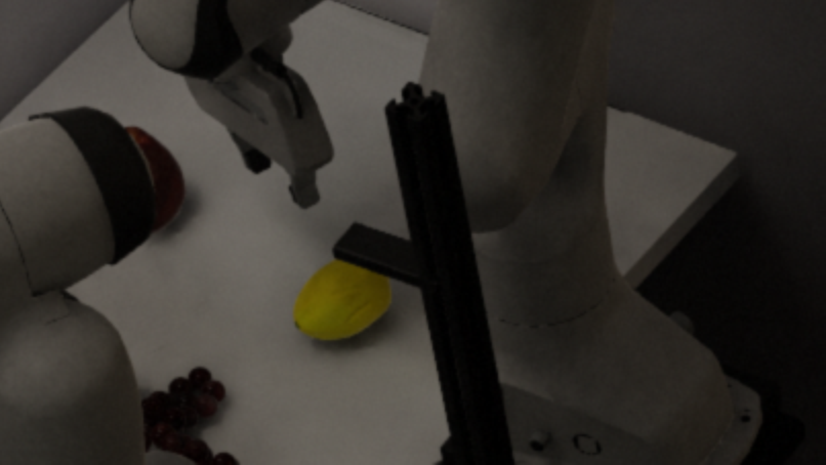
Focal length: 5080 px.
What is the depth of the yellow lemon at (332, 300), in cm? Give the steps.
Real span ≈ 6.8 cm
Endpoints: (301, 290), (381, 317)
Span in pixels = sqrt((381 - 301)^2 + (317 - 290)^2) = 84 px
Depth = focal length * real span / span in pixels = 5080 * 6.8 / 84 = 411.2 cm
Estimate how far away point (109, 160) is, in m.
3.178
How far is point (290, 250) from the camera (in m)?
4.171
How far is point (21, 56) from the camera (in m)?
4.364
